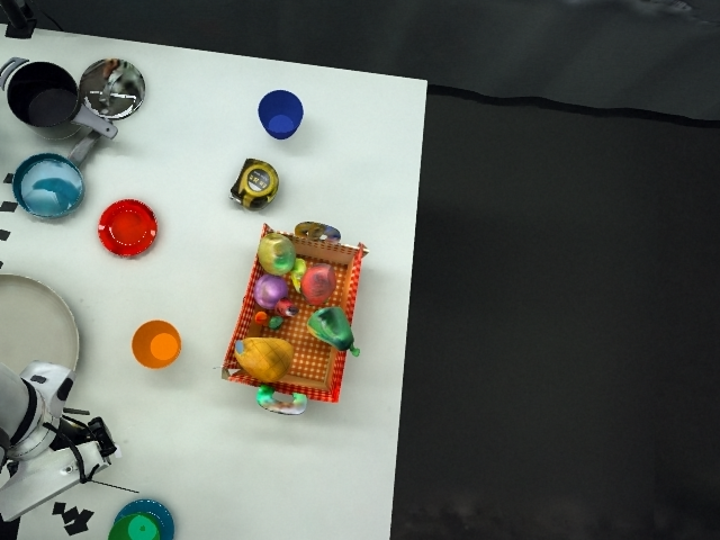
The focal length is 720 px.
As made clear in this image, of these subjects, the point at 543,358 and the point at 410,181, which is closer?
the point at 410,181

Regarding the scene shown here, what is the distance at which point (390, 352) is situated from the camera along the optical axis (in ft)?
4.166

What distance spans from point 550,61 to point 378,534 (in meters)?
1.281

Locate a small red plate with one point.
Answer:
(134, 233)

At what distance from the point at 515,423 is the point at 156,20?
1.450m

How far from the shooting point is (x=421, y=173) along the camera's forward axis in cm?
212.7

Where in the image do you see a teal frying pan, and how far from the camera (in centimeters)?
(33, 188), 124.6 centimeters

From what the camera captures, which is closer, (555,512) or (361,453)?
(361,453)

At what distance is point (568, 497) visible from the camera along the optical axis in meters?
2.029

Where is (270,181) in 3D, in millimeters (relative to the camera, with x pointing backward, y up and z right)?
(-1244, 153, -155)

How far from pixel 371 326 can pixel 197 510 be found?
16.73 inches

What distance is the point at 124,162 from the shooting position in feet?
4.170

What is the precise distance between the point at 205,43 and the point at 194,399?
1.086 meters

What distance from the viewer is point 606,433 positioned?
206.8 centimetres

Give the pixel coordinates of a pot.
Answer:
(37, 98)

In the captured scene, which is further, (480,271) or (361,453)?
(480,271)

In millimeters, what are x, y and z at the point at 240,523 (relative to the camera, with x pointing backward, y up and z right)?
(-1201, -424, -200)

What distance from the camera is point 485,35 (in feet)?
5.841

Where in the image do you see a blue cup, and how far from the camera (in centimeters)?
(278,123), 130.9 centimeters

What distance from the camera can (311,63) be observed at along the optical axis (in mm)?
1993

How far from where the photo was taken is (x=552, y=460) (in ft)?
6.694

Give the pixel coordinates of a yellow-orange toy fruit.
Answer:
(270, 358)
